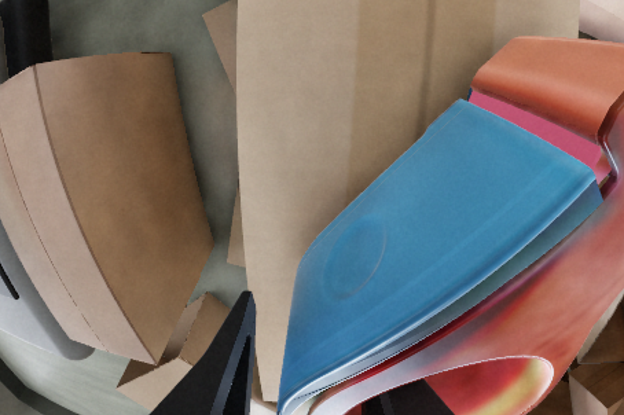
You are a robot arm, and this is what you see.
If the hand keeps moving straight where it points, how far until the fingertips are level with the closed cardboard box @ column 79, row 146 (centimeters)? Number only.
9.1
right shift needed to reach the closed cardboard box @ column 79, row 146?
No.
